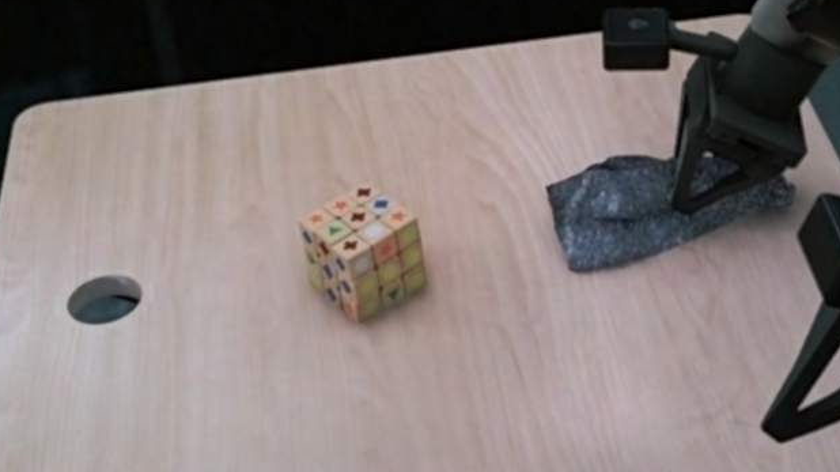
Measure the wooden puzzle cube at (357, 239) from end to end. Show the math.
True span ≈ 7.8 cm
Endpoints: (334, 199), (394, 303)
Span in the image = √((394 - 334)² + (303 - 199)²) = 120 px
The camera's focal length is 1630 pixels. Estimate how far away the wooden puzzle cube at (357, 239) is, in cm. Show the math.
Distance from the camera = focal length · true span / span in the image = 1630 · 7.8 / 120 = 106.0 cm
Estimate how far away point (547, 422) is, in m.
0.967
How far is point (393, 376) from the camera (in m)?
1.009
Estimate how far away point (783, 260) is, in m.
1.064
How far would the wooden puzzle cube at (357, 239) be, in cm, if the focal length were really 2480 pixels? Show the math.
Distance from the camera = focal length · true span / span in the image = 2480 · 7.8 / 120 = 161.2 cm
